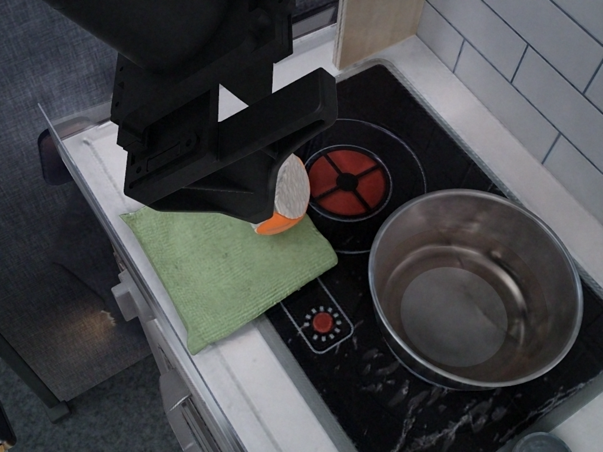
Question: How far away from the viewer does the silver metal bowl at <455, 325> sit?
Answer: approximately 420 mm

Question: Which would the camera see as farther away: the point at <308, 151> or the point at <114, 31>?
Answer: the point at <308, 151>

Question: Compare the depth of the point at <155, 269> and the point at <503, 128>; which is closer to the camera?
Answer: the point at <155, 269>

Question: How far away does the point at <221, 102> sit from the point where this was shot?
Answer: approximately 507 mm

